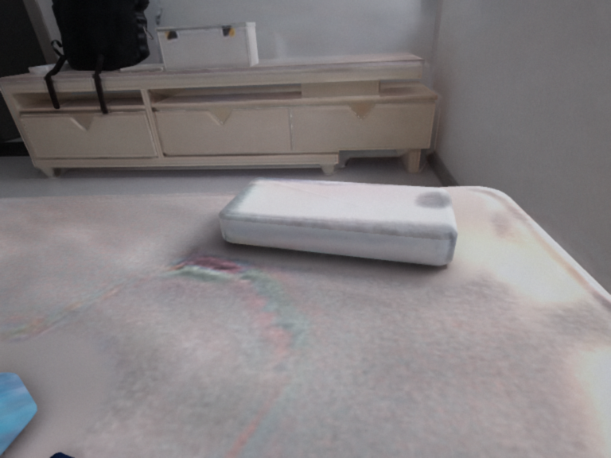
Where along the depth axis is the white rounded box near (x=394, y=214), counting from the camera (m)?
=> 0.21
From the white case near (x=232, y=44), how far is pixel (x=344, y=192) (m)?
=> 1.29
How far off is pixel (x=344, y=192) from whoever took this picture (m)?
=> 0.24
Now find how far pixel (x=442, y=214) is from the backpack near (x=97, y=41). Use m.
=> 1.66
